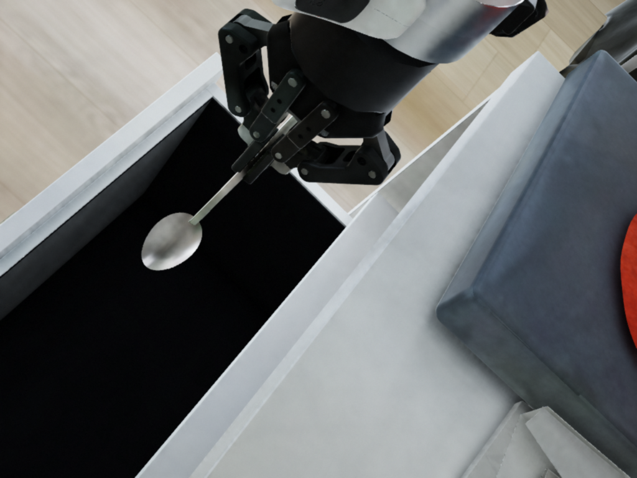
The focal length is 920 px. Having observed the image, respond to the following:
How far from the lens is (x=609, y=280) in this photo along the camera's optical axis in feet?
1.785

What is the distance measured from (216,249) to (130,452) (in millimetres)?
228

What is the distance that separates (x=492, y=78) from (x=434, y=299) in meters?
1.185

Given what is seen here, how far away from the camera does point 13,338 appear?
2.784 feet

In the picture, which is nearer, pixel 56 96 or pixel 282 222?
pixel 282 222

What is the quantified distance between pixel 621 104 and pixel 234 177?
27.3 centimetres

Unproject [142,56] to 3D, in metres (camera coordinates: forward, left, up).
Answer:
(1.264, 0.243, 0.252)

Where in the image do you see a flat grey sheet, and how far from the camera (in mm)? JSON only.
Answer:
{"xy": [493, 454], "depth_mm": 490}

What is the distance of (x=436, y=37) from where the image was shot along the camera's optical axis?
1.401 ft

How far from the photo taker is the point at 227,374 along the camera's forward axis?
0.675 meters

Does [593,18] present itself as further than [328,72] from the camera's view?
Yes

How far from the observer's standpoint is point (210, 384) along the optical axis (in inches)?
36.38

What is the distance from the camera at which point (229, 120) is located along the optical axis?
82.7cm

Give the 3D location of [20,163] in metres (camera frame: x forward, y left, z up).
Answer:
(1.106, 0.359, 0.091)

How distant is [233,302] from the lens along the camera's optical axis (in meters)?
0.975

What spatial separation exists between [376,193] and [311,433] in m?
0.408

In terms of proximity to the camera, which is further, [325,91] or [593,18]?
[593,18]

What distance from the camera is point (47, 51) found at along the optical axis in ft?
3.906
